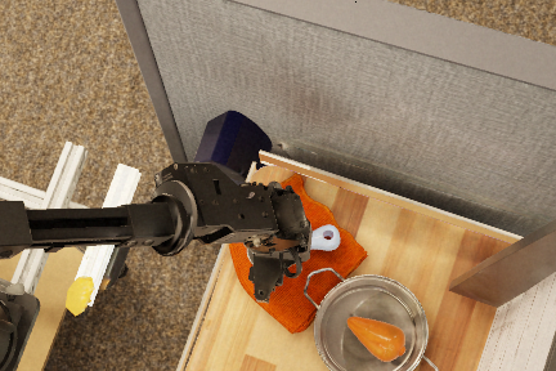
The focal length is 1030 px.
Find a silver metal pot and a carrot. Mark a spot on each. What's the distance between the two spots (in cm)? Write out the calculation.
Silver metal pot: pixel (337, 352), depth: about 91.3 cm
Carrot: pixel (385, 334), depth: about 88.2 cm
Gap in the image plane: about 4.2 cm
Depth gap = 91.3 - 88.2 = 3.1 cm
Straight-line distance = sqrt(gap in the image plane^2 + depth gap^2) = sqrt(4.2^2 + 3.1^2) = 5.2 cm
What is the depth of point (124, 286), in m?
1.485
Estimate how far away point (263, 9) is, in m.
0.721
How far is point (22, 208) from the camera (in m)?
0.607
